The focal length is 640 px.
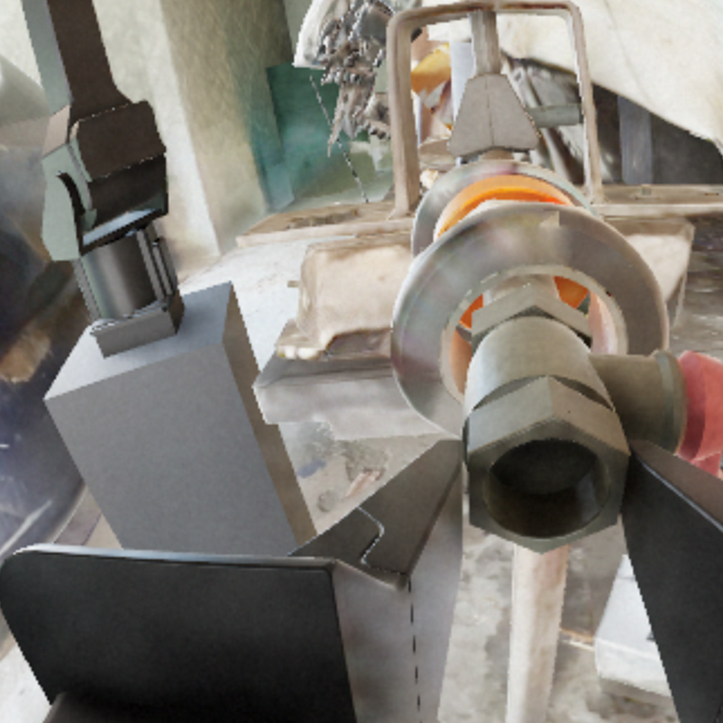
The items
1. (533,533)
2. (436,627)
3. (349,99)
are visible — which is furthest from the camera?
(349,99)

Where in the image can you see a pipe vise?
[344, 284]

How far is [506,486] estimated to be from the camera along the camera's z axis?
11.4cm

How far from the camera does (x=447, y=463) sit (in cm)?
9.4

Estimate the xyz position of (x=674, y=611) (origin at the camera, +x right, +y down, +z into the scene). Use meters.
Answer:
(0.043, 0.034, 0.076)

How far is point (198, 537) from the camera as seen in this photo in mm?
496

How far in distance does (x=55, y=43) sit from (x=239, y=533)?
38.8 cm

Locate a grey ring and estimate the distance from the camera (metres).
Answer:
(618, 331), 0.162 metres

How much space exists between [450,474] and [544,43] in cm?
38.3

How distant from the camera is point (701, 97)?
1.090ft

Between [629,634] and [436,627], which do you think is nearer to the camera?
[436,627]

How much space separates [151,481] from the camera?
0.468m

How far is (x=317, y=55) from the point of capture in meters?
0.684

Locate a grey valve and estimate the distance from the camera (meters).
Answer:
(526,373), 0.105 meters

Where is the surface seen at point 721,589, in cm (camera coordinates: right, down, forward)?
(4.2, 2.6, 6.3)

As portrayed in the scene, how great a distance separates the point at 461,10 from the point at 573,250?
20.9cm

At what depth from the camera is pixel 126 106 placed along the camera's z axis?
0.397 metres

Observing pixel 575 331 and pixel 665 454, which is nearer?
pixel 665 454

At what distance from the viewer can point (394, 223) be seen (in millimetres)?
343

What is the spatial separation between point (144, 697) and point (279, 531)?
475 mm
